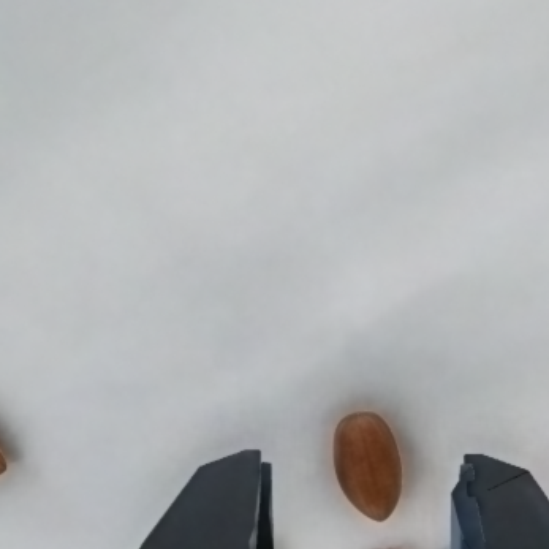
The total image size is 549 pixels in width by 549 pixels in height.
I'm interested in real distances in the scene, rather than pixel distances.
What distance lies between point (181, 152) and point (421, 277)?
0.140 ft

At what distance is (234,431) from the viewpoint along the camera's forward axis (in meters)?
0.244

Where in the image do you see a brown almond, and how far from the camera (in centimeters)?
(363, 486), 23.7 centimeters

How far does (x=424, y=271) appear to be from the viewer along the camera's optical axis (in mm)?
231

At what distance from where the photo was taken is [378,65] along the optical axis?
0.723ft

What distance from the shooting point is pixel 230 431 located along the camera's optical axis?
0.801 ft

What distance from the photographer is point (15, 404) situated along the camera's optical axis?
0.807ft

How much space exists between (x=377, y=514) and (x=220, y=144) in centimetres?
6.6

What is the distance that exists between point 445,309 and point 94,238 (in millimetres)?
57

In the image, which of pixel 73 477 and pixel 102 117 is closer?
pixel 102 117

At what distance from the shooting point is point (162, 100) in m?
0.226

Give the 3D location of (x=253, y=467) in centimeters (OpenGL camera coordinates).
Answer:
(-0.3, -2.9, -21.7)

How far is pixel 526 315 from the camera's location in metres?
0.232

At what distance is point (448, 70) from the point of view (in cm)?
22.0

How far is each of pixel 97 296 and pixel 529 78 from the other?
0.253 ft

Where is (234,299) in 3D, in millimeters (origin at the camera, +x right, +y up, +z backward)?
(-6, -4, -236)
